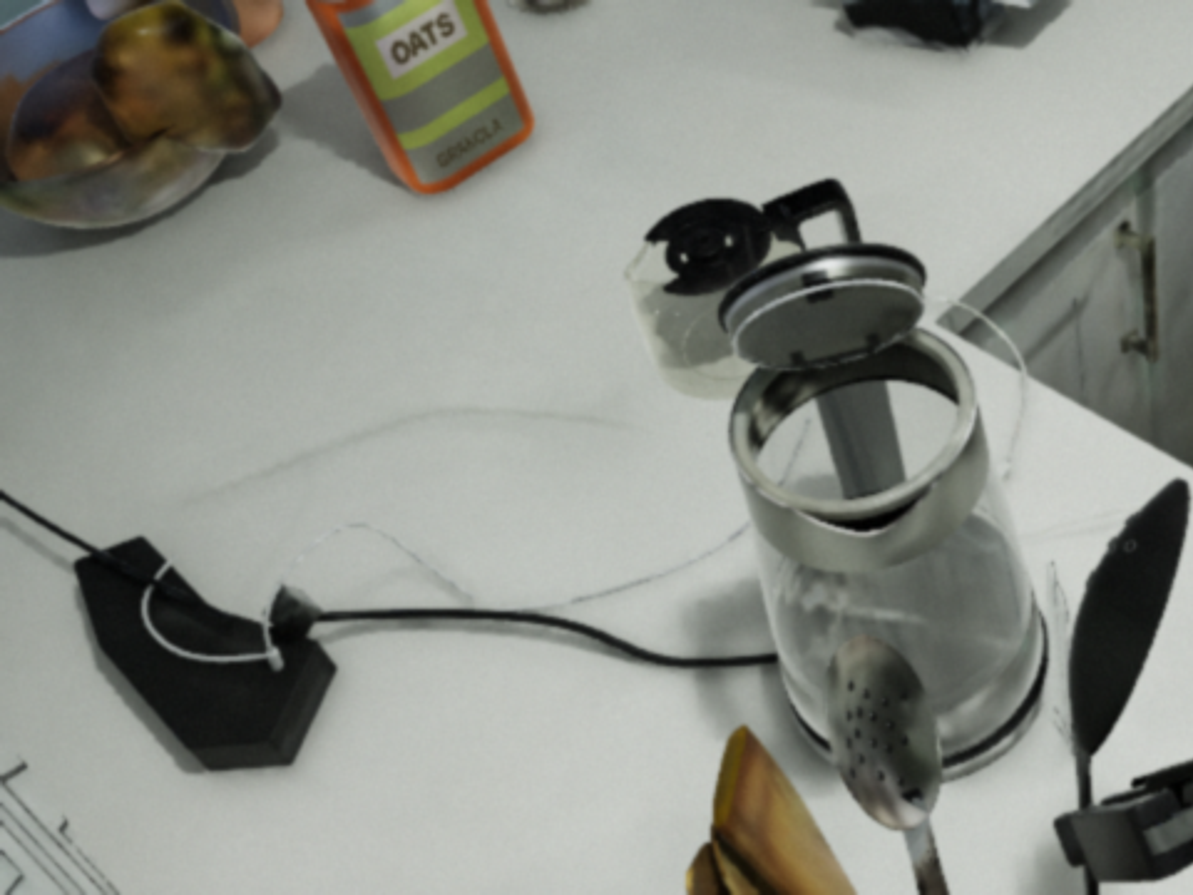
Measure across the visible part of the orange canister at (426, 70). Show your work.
Actual span ~ 12.9 cm
Endpoints: (358, 104), (501, 33)
Span in the image = sqrt((501 - 358)**2 + (104 - 33)**2) = 160 px
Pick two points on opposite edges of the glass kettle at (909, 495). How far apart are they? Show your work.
Actual span ~ 12.6 cm
Endpoints: (753, 534), (998, 473)
Span in the image = sqrt((998 - 753)**2 + (534 - 473)**2) = 252 px
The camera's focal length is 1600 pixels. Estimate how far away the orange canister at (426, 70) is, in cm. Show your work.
Distance from the camera = focal length * actual span / span in the image = 1600 * 12.9 / 160 = 129.0 cm
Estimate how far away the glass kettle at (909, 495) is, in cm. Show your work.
Distance from the camera = focal length * actual span / span in the image = 1600 * 12.6 / 252 = 80.0 cm
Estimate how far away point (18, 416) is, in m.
1.268
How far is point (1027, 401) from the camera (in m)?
1.071
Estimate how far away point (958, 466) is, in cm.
75.5
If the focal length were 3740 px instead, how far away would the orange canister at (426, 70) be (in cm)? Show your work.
Distance from the camera = focal length * actual span / span in the image = 3740 * 12.9 / 160 = 301.5 cm
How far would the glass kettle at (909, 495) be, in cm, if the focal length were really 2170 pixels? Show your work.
Distance from the camera = focal length * actual span / span in the image = 2170 * 12.6 / 252 = 108.5 cm
